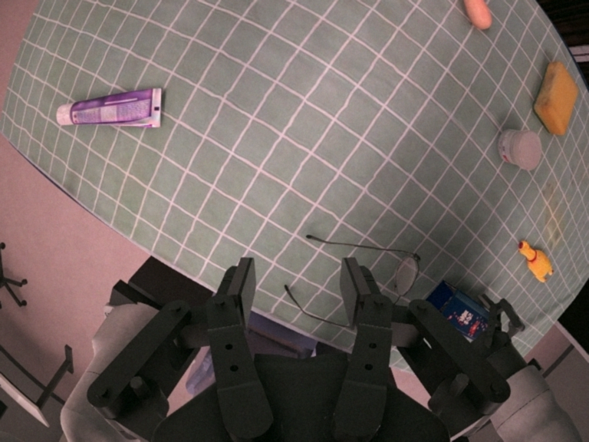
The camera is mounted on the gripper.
Depth comparison between the small lidded jar located at 503,146 and the yellow rubber chicken located at 537,268: which is farther? Answer in JSON. Answer: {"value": "yellow rubber chicken"}
Along the viewing direction, how far away is the wire rimmed eyeglasses located at 406,269? I need it in cm. Answer in JSON. Answer: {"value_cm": 32.5}
Please tell me the depth of point 143,223 as seen from the camera. I need it in cm. Answer in JSON. Answer: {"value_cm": 32.1}
What is the distance between the camera and the yellow sponge located at 556,93? I need it in cm. Answer in JSON. Answer: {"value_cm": 21.0}
From the camera, how far is point 269,366? I need it in cm. Answer in JSON. Answer: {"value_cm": 7.4}
Give me the direct distance from the small lidded jar located at 503,146 to the yellow sponge located at 556,93. I need it in cm. Answer in JSON. Answer: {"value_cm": 14.3}
For this image, is point 391,53 less than 40 centimetres away from the camera? Answer in JSON. Answer: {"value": true}
Depth comparison between point 302,211 and point 269,97: which is farther? Answer in JSON. Answer: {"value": "point 302,211"}
